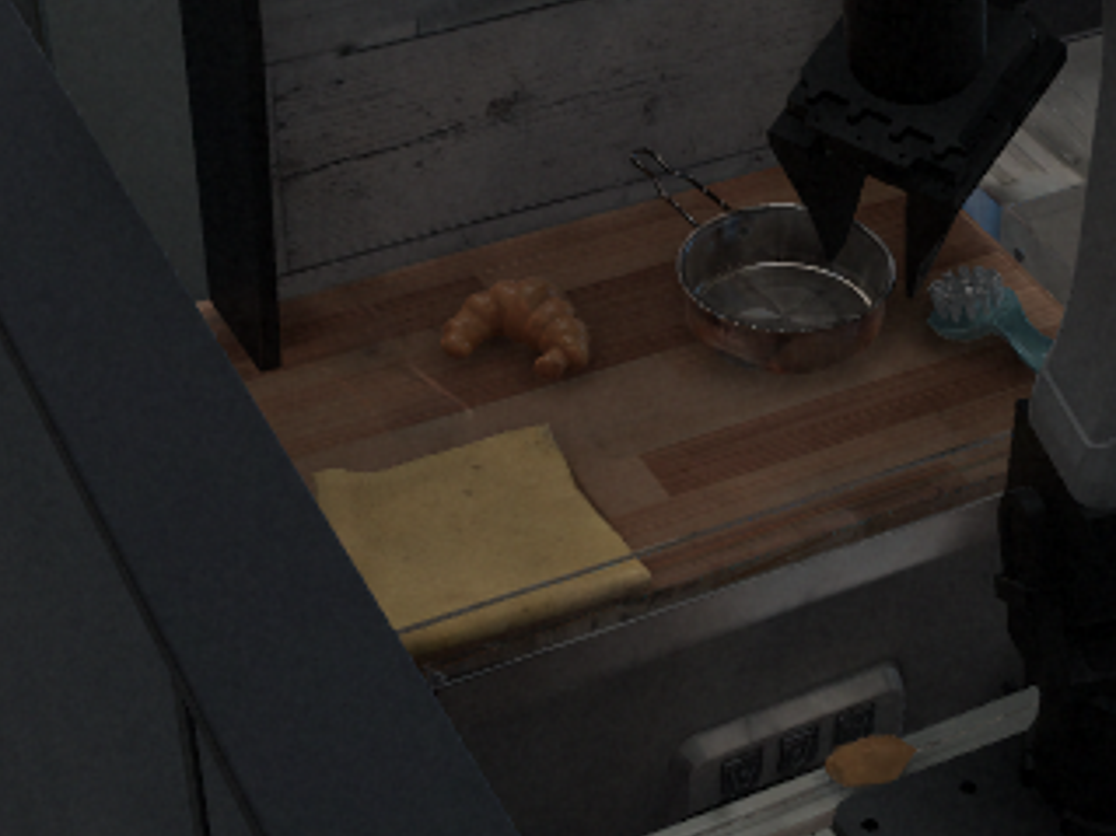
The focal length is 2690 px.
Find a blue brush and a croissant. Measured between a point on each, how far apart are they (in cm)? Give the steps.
Blue brush: pixel (960, 306), depth ≈ 119.2 cm
Croissant: pixel (526, 306), depth ≈ 117.0 cm
Offset in the image plane ≈ 19.0 cm
Depth offset = 119.2 − 117.0 = 2.2 cm
Straight-line distance = √(offset in the image plane² + depth offset²) = √(19.0² + 2.2²) = 19.1 cm
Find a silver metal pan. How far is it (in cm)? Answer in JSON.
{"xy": [757, 271], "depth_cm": 123.4}
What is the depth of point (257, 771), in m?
0.74
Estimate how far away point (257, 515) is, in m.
0.82
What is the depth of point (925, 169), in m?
1.08
